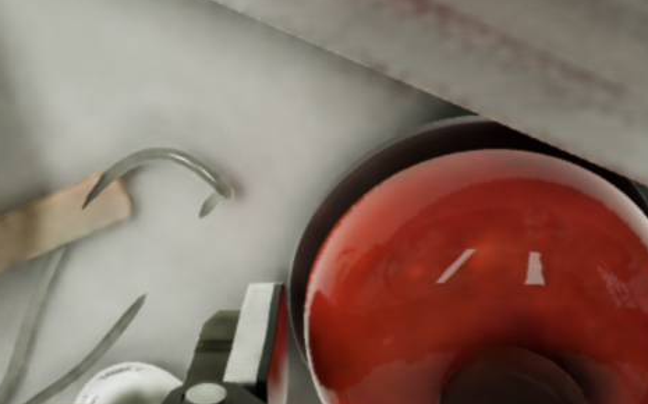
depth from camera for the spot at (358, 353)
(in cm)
13.6 centimetres.

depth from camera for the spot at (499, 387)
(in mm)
125 millimetres.

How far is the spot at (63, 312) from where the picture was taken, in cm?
16.8 centimetres.

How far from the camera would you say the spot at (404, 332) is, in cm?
13.2 centimetres.

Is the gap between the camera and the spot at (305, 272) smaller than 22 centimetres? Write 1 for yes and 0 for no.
1

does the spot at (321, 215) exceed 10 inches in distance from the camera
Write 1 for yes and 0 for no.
0

